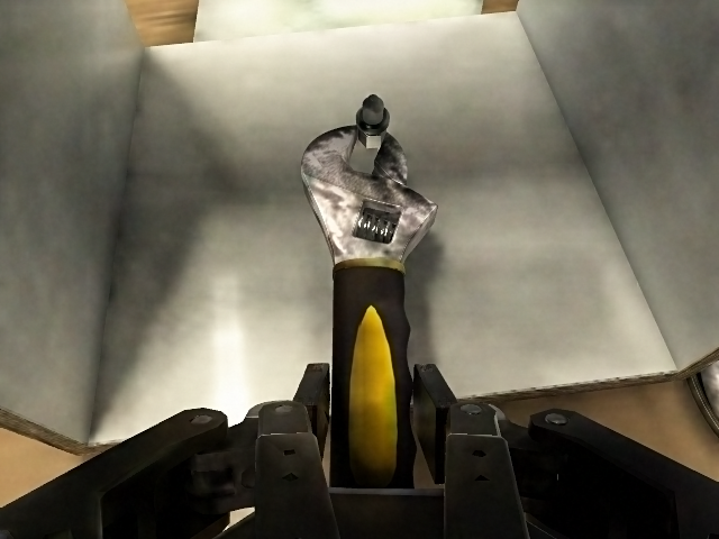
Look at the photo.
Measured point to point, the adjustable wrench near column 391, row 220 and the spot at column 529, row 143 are 6.9 inches apart.
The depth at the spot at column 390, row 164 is 8.2 inches.
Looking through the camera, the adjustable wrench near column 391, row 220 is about 7.7 inches away.
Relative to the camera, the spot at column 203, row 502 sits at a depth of 4.6 inches.
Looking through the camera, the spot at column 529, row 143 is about 12.9 inches away.
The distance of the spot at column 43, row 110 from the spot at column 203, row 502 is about 8.1 inches.
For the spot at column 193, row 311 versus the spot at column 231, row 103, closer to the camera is the spot at column 193, row 311.
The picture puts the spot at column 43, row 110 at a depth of 9.3 inches.
